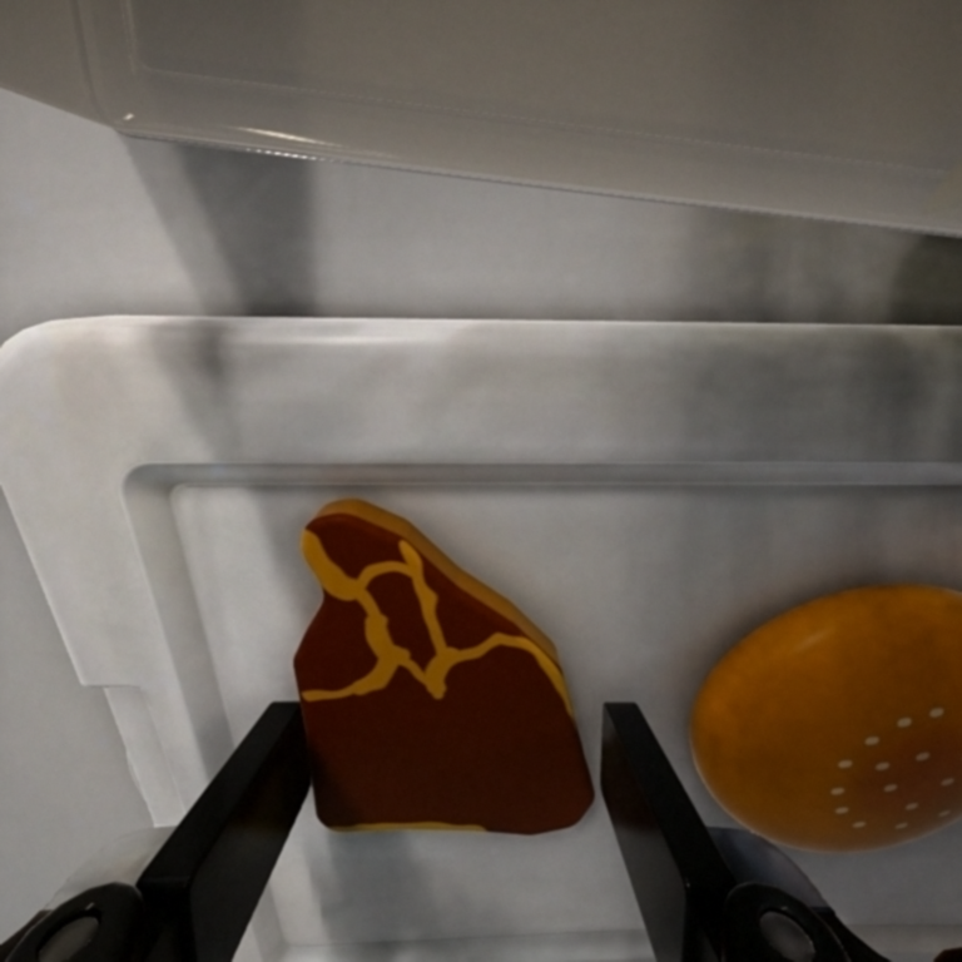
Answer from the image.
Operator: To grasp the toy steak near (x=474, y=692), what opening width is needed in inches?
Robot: 2.0 inches.
